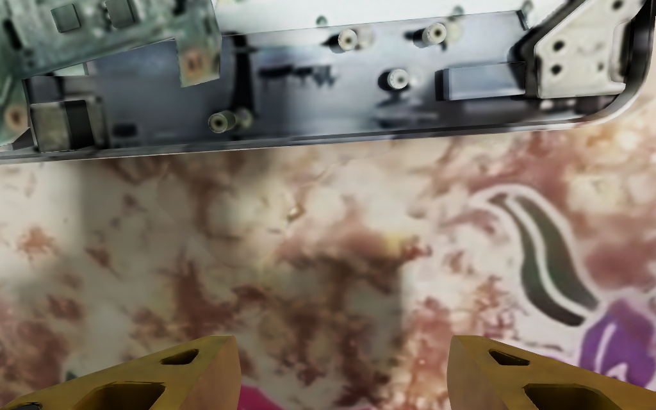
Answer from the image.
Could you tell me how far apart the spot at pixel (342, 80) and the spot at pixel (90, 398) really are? about 86 millimeters
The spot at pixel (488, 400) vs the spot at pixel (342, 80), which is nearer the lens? the spot at pixel (488, 400)
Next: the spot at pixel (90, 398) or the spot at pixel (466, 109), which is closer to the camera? the spot at pixel (90, 398)
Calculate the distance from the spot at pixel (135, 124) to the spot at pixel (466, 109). about 85 millimeters
